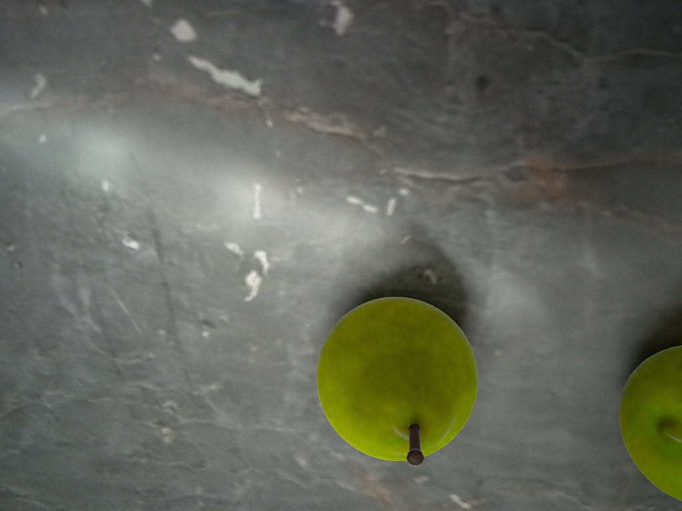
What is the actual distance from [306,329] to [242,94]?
5.3cm

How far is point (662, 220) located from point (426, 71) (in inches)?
2.15

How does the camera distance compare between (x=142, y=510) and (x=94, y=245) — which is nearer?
(x=94, y=245)

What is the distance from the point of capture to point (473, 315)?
143 millimetres

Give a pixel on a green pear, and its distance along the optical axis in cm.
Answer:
(405, 366), 11.7 cm

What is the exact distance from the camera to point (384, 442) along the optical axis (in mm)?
115

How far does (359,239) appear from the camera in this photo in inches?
5.35

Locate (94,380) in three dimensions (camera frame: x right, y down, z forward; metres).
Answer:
(-0.058, 0.029, 0.158)

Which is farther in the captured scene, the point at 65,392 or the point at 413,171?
the point at 65,392

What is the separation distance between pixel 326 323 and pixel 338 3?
6.6 centimetres

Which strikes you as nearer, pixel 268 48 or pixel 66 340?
pixel 268 48

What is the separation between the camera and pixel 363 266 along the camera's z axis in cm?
13.9

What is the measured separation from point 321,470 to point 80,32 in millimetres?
113

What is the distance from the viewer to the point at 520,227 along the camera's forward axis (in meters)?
0.132

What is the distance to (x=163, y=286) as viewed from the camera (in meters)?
0.144

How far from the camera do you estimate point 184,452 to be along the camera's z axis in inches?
6.58

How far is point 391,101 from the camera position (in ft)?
0.400

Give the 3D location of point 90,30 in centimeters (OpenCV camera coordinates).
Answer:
(-4.5, -4.0, 12.0)
